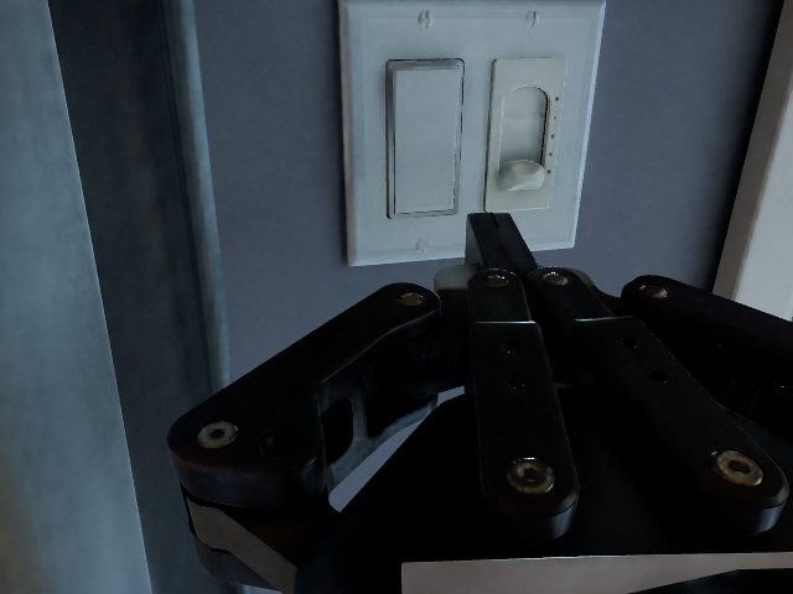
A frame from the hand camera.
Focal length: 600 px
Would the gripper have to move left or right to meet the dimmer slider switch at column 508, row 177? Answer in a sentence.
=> The dimmer slider switch at column 508, row 177 lies to the gripper's right.
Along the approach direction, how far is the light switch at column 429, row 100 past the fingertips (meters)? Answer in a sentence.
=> Moving straight along its axis, the tool tip reaches the level of the light switch at column 429, row 100 after 0.105m.
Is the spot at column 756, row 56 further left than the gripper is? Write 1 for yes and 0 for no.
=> 0
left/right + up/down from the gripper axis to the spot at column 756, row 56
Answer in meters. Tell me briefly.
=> Go 0.152m right and 0.031m up.
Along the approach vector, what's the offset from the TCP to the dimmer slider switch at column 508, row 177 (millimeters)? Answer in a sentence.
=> Only counting the approach direction, the dimmer slider switch at column 508, row 177 is forward of the fingertip plane by 106mm.
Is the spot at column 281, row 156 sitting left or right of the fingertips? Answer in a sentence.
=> Compared with the jaws, the spot at column 281, row 156 is off to the left.
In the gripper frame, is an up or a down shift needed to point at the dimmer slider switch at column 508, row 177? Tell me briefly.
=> Go down.
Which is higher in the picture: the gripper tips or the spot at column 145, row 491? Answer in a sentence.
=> In the picture, the gripper tips appear higher than the spot at column 145, row 491.
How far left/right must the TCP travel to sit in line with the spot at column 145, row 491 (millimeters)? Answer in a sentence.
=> Measured sideways from the fingers, the position of the spot at column 145, row 491 is 127mm left.
